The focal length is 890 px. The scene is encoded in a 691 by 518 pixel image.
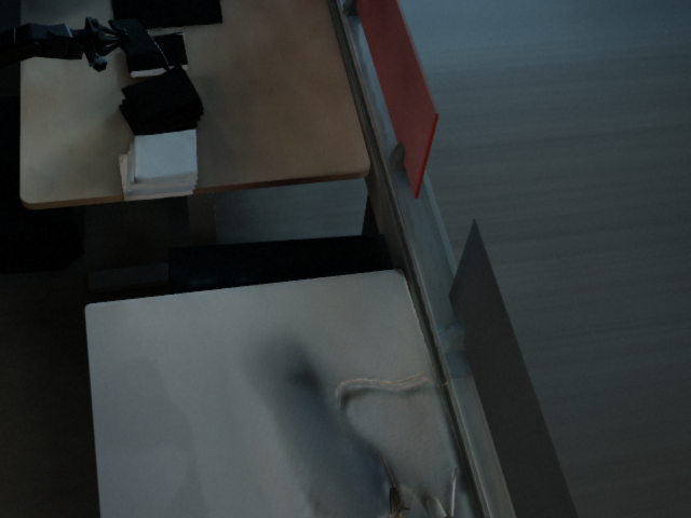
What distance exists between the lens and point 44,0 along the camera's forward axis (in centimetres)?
264.8

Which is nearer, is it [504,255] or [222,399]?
[222,399]

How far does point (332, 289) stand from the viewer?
7.010 ft

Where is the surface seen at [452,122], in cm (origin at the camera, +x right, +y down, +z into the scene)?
(42.5, -54.0, 351.9)

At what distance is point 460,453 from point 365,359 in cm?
30.0

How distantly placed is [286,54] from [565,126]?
4.661 feet

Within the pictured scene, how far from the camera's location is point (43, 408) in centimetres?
270.2

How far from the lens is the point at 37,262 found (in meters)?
2.899

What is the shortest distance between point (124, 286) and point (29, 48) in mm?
991

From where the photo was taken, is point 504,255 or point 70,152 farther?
point 504,255

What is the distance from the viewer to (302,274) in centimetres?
231.0

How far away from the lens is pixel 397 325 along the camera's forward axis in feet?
6.872

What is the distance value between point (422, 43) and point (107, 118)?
1755mm

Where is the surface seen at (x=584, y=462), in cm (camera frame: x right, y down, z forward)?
(73.7, 62.7, 274.2)

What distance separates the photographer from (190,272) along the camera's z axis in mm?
2287

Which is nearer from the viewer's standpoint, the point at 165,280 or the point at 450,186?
the point at 165,280

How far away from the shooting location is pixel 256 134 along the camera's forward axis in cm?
241.2

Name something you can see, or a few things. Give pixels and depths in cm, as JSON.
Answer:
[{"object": "folded white towel", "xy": [124, 164], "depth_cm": 229.9}, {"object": "folded black towel", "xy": [132, 45], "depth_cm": 227.9}]
